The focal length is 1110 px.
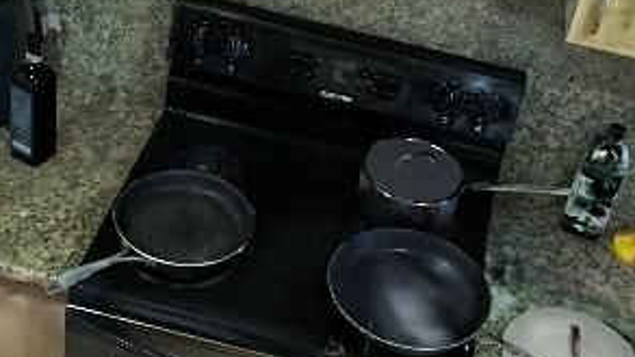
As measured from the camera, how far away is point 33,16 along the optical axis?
2.53m

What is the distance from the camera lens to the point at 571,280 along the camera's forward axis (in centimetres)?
236.6

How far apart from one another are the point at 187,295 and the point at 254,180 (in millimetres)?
367

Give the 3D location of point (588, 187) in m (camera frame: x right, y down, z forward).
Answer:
(0.580, 0.018, 2.391)

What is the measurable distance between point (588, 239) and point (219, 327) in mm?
888

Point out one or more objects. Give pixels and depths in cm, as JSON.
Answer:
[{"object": "dark oil bottle", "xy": [24, 113], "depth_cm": 230.0}, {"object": "frying pan", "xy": [441, 291], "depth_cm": 219.1}, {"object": "pot", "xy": [367, 197], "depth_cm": 230.0}]

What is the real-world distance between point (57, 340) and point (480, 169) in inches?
37.89

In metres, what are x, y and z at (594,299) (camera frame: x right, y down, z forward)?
(0.576, 0.251, 2.332)

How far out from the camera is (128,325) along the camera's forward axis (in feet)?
6.89

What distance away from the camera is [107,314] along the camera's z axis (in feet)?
6.87

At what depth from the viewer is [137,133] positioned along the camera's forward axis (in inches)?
99.42

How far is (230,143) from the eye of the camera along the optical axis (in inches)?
96.96

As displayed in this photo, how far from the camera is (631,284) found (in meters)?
2.38

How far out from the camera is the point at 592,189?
7.841 ft
